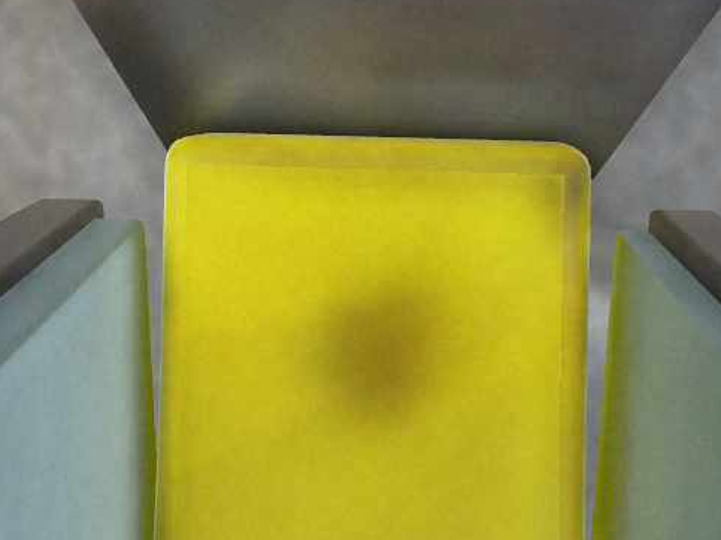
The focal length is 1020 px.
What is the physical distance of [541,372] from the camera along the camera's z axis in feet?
0.197

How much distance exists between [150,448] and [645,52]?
1.62 inches

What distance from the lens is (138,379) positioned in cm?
6.5

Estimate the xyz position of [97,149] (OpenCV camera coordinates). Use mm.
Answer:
(-30, -14, 118)

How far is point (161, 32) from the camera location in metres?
0.066

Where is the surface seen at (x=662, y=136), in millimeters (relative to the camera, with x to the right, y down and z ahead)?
(33, -15, 113)

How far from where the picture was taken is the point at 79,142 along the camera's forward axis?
0.118m

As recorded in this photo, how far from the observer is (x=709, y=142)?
0.362 feet

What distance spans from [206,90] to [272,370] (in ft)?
0.061

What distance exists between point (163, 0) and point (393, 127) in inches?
0.66

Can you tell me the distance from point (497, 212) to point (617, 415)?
0.052 ft

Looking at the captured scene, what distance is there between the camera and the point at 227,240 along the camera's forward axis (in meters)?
0.061

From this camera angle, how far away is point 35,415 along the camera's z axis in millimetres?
46

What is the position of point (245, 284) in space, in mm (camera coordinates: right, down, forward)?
(-7, 1, 61)

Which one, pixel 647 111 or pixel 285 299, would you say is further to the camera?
pixel 647 111

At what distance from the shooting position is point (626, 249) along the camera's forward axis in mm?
63

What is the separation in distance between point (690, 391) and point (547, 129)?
2.1 cm

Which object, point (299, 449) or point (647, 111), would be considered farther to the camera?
point (647, 111)

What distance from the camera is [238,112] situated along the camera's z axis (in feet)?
0.216

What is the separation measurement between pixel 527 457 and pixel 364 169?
2.0 cm

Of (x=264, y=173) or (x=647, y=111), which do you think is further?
(x=647, y=111)
